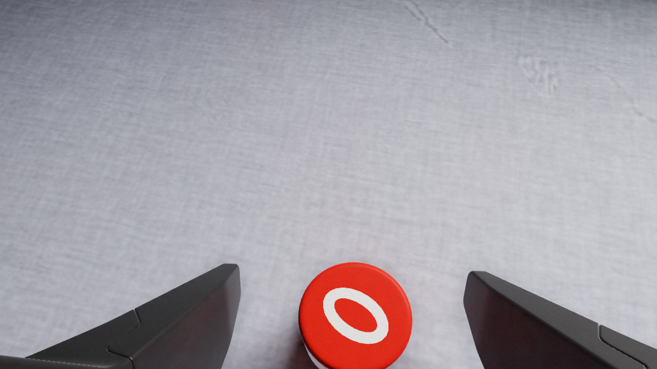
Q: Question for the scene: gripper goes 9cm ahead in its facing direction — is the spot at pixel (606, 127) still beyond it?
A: No
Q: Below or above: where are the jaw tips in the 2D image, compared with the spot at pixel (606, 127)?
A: Below
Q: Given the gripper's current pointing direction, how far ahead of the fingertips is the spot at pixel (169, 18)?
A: 10.5cm
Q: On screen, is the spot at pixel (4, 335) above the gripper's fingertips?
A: No
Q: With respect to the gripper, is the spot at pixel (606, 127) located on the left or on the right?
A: Right
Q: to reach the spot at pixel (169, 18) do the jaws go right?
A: No
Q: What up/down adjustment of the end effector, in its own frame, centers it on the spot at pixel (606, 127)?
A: 3.4cm up
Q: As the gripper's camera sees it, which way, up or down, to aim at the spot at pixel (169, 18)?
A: Up
